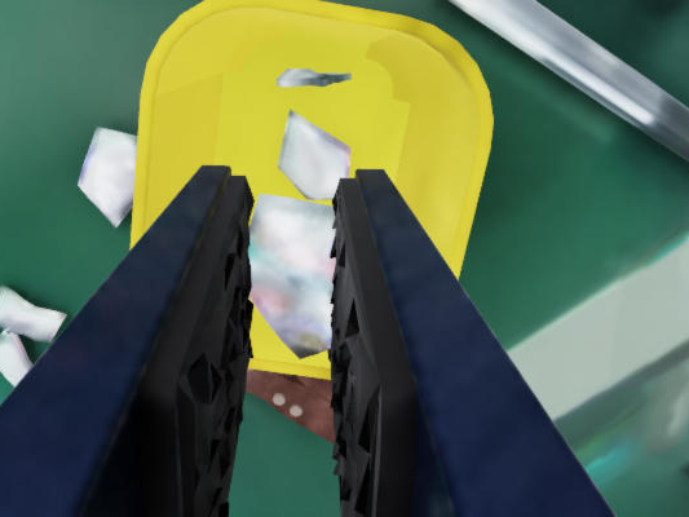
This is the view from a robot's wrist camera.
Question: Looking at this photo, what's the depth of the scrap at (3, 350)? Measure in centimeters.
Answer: 17.4 cm

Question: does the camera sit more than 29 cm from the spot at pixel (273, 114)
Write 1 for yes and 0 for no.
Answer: 0

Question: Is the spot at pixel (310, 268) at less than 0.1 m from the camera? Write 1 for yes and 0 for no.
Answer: 1

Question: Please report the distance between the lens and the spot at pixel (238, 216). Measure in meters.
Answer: 0.071 m

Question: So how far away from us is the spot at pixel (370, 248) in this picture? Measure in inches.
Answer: 2.4 in

